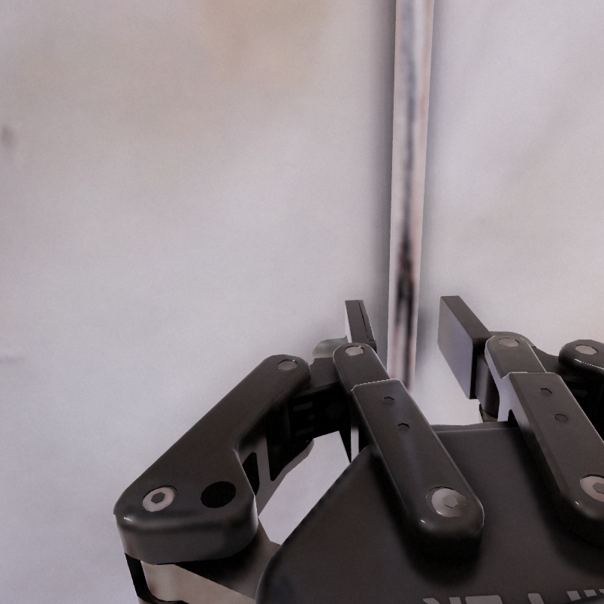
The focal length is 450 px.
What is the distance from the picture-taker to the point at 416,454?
0.08 meters

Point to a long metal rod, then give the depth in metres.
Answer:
[402, 255], 0.158 metres

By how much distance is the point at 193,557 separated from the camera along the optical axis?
0.250 ft

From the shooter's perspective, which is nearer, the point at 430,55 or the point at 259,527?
the point at 259,527

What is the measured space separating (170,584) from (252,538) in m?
0.02

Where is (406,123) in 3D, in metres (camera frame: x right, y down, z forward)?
(0.034, -0.057, 0.141)

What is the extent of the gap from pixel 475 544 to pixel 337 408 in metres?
0.06

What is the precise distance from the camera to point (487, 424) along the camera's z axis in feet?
0.32

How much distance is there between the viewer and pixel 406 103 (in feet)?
0.46

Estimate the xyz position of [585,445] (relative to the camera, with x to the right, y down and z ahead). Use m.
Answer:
(0.050, 0.025, 0.077)

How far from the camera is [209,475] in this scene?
3.27 inches

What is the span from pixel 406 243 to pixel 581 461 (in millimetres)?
96

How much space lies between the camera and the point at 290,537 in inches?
2.94

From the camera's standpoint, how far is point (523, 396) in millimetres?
92

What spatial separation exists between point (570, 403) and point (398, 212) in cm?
8.5

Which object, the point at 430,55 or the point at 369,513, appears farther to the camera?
the point at 430,55

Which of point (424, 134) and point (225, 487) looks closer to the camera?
point (225, 487)

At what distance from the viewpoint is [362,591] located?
0.06 m
